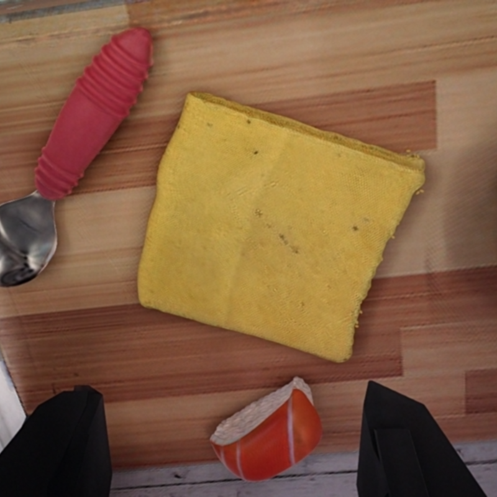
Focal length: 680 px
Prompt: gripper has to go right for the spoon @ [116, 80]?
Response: Nope

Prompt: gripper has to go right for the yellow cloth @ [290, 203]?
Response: Yep

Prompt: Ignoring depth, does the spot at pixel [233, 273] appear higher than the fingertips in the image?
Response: Yep.

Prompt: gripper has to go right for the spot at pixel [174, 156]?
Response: Nope

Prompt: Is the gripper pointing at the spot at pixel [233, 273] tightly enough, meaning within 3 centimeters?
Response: Nope

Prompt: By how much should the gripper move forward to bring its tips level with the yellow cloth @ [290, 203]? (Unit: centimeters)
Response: Something like 15.6 centimeters.

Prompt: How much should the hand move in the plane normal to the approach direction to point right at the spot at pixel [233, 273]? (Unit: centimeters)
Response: Shift 0.7 centimeters to the left and 4.4 centimeters down.

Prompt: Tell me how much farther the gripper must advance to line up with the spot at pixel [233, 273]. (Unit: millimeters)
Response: 160 millimeters in the pointing direction.

